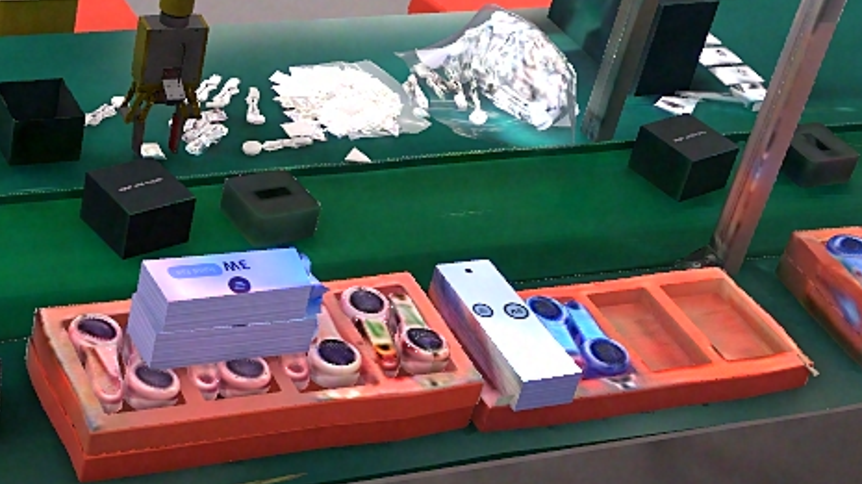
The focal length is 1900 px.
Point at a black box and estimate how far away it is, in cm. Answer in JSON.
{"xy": [156, 216], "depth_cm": 254.4}
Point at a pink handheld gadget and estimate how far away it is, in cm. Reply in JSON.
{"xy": [97, 340], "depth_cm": 226.1}
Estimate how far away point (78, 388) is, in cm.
220.2
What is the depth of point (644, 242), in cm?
278.7
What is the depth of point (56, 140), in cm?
267.8
